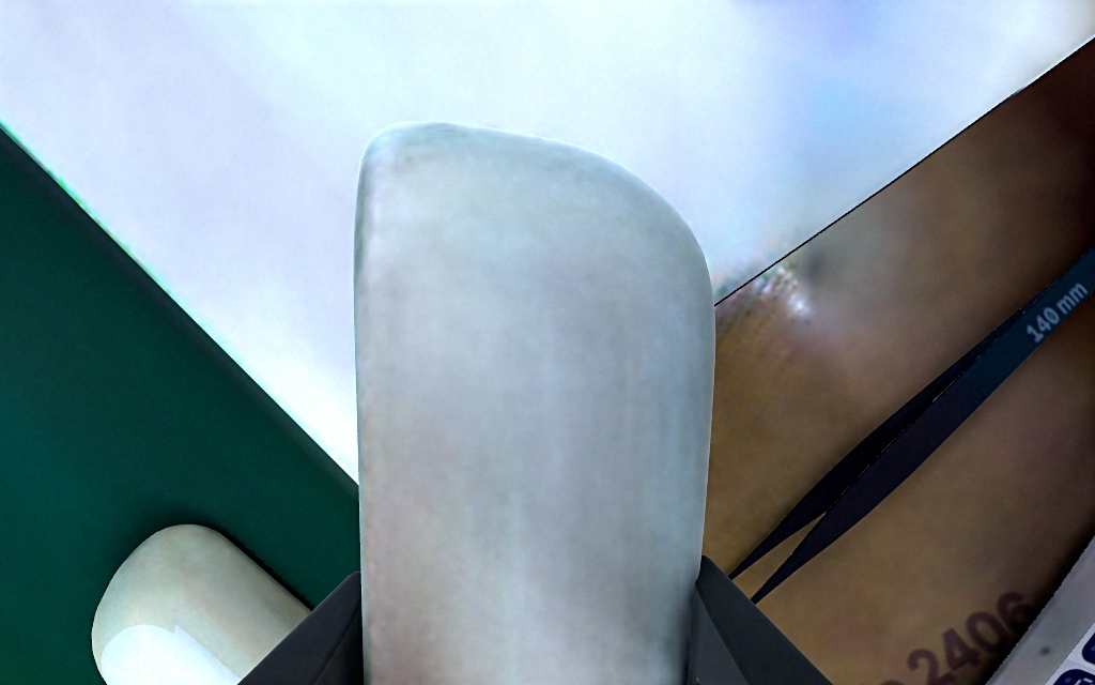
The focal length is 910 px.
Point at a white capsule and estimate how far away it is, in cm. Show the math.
Location: (558, 465)
Opposite edges: (356, 402), (713, 402)
Apparent size = 713 - 356 = 357 px
True size ~ 3.5 cm
Depth = focal length * true size / apparent size = 910 * 3.5 / 357 = 8.9 cm
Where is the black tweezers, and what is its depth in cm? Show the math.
Location: (898, 456)
Opposite edges: (905, 404), (941, 444)
Apparent size = sqrt((941 - 905)**2 + (444 - 404)**2) = 54 px
True size ~ 1.2 cm
Depth = focal length * true size / apparent size = 910 * 1.2 / 54 = 20.2 cm
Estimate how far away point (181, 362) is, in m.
0.225
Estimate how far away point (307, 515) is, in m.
0.238
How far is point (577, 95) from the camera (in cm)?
20.3
